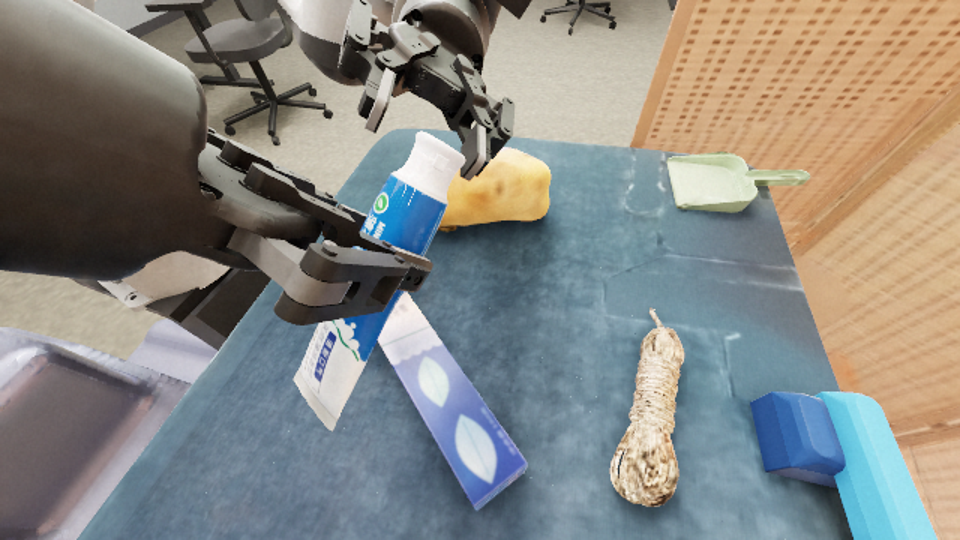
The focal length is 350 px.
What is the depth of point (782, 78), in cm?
60.2
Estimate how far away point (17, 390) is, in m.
0.404
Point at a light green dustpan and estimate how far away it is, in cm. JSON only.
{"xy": [731, 177], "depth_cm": 57.8}
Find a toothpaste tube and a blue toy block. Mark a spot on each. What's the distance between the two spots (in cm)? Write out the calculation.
Toothpaste tube: at (405, 194), depth ≈ 19.1 cm
Blue toy block: at (842, 458), depth ≈ 28.3 cm
Offset in the image plane ≈ 38.9 cm
Depth offset = 28.3 - 19.1 = 9.2 cm
Total distance = √(offset in the image plane² + depth offset²) = √(38.9² + 9.2²) = 40.0 cm
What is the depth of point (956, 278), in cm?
69.4
